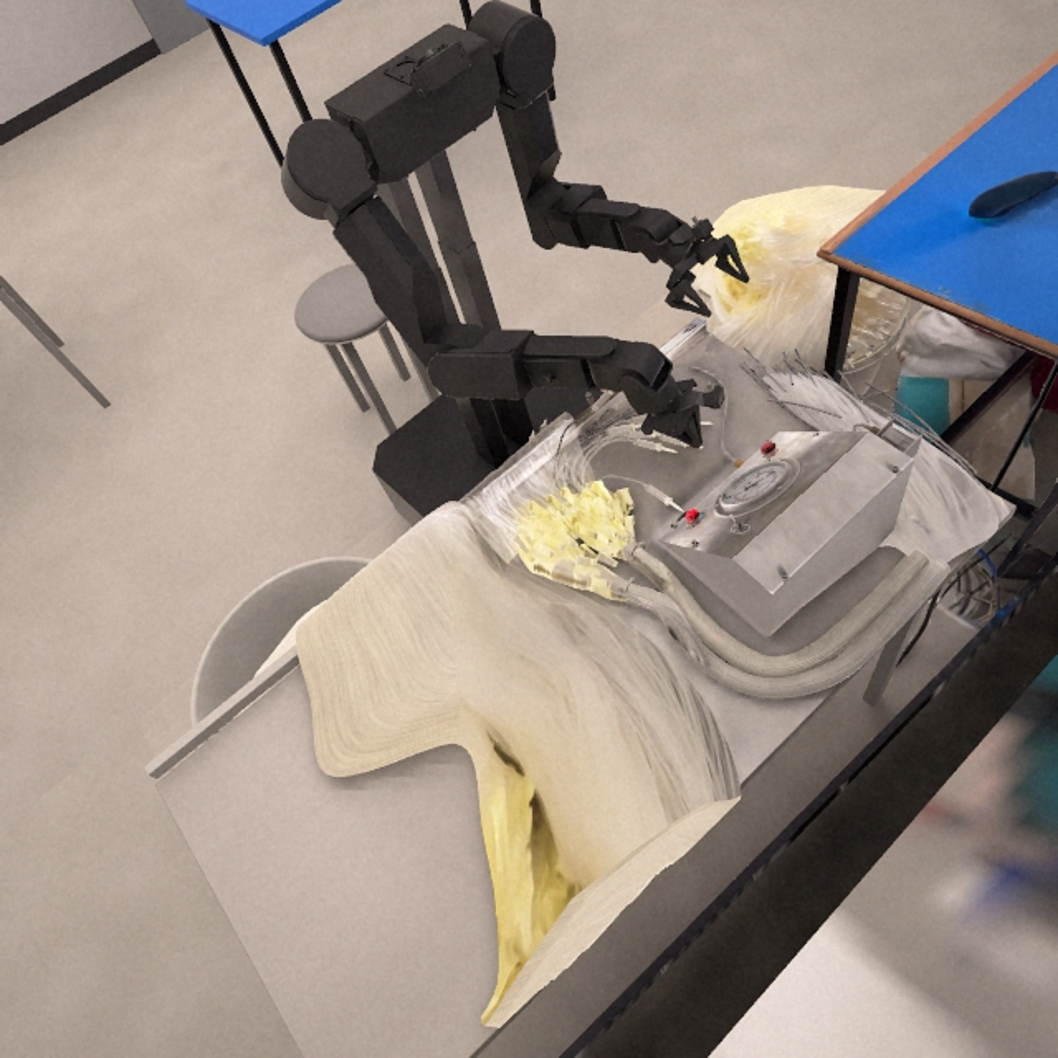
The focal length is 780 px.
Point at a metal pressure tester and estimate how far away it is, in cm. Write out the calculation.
Position in the image: (824, 509)
Edge pixels: (714, 592), (892, 423)
Apparent size = sqrt((892 - 714)**2 + (592 - 423)**2) = 245 px
Actual size ~ 32.9 cm
Depth = focal length * actual size / apparent size = 780 * 32.9 / 245 = 104.7 cm
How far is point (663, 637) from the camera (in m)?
1.148
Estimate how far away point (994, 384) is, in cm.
185.3
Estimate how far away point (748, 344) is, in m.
2.024
